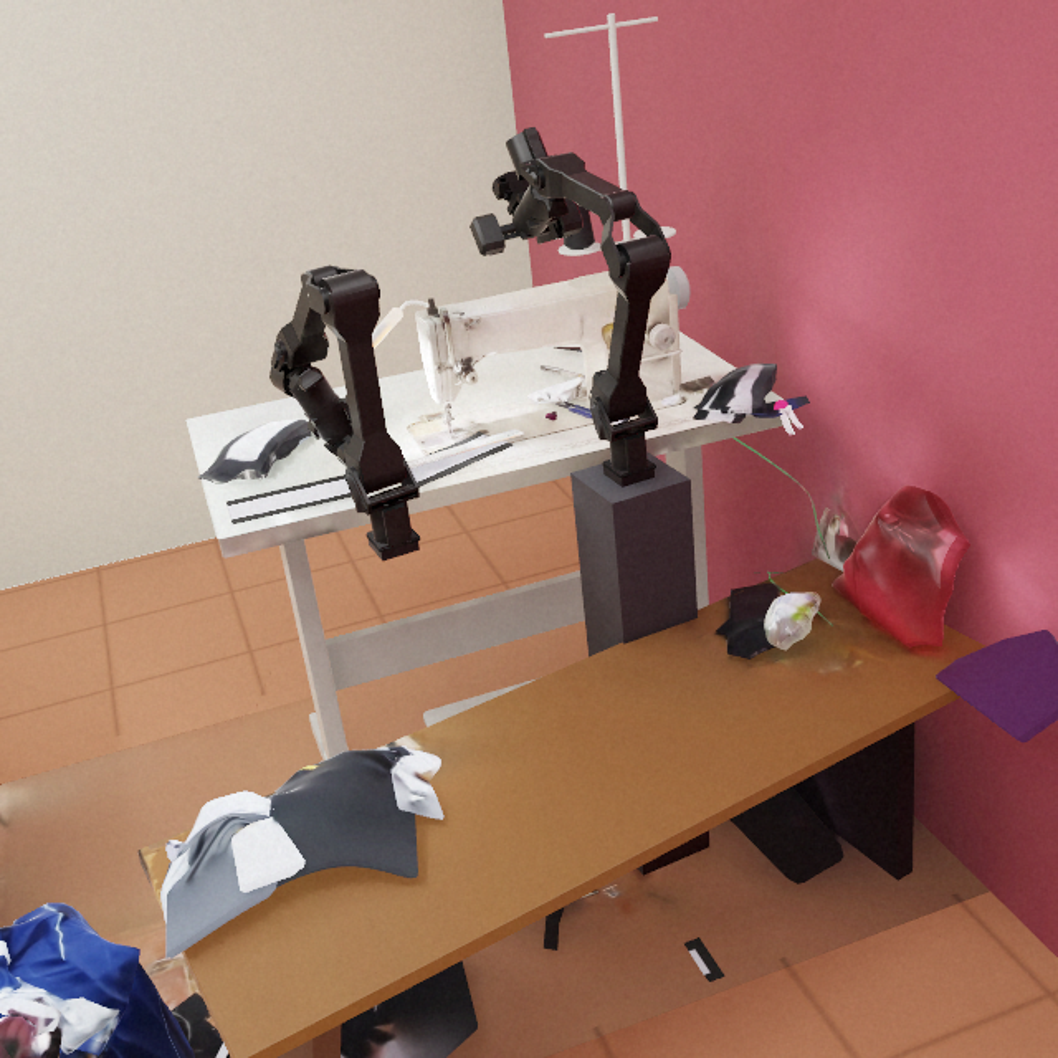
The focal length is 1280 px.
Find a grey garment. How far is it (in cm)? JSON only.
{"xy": [223, 875], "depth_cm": 158.7}
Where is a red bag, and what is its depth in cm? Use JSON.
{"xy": [885, 582], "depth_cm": 197.3}
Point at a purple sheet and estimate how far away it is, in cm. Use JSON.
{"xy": [1009, 685], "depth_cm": 180.2}
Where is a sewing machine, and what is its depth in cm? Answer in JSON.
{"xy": [518, 318], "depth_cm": 215.6}
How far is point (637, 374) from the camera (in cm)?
194.2
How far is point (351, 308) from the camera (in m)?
1.715
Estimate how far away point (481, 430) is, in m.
2.256
